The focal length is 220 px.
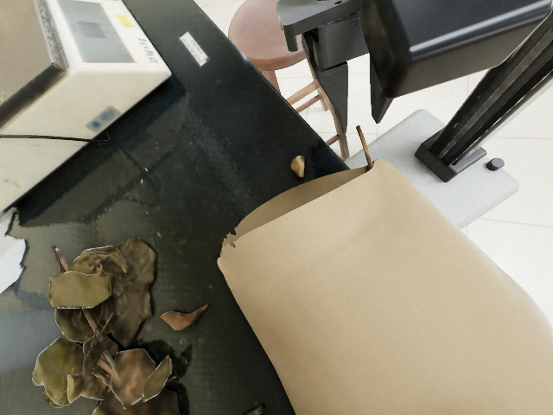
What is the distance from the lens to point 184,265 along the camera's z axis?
0.236 m

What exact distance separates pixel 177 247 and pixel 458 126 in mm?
790

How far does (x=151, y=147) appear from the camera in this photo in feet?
0.977

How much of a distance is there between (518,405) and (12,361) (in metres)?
0.466

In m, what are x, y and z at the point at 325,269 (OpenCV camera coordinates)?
(0.033, 0.042, 0.147)

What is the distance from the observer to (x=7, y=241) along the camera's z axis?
31.9 cm

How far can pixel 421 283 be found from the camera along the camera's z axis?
0.408 feet

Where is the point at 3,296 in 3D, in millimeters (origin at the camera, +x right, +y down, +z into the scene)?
(-370, 121, 294)

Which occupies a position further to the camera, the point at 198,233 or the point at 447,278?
the point at 198,233

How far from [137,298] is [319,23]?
0.286m

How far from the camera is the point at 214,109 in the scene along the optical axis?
28.7 cm

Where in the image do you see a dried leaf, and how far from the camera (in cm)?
(126,305), 23.3 cm

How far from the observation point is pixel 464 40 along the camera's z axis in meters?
0.064

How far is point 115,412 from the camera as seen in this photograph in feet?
0.653

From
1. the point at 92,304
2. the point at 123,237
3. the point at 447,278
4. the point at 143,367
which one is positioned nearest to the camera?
the point at 447,278

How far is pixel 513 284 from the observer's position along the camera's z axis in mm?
151

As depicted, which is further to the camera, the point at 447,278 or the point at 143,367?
the point at 143,367

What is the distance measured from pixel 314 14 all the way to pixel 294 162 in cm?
12.6
